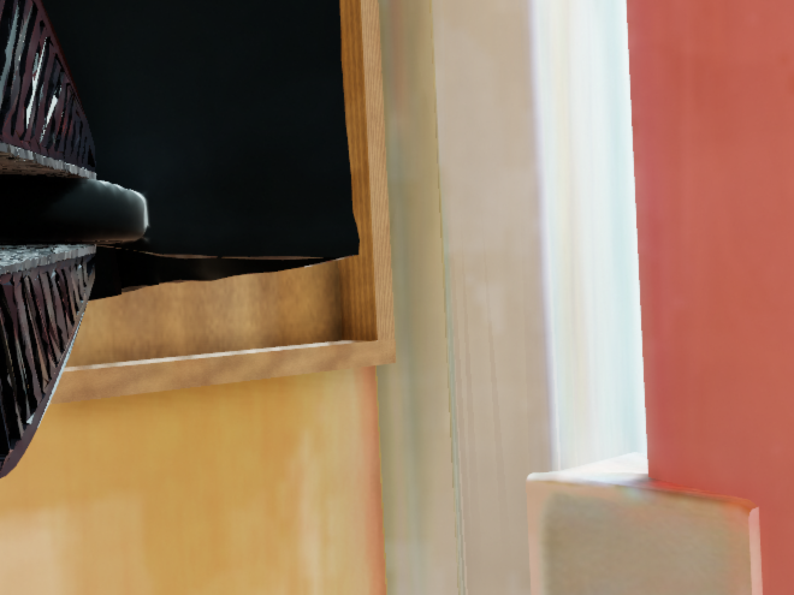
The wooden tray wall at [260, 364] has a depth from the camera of fourteen inches.
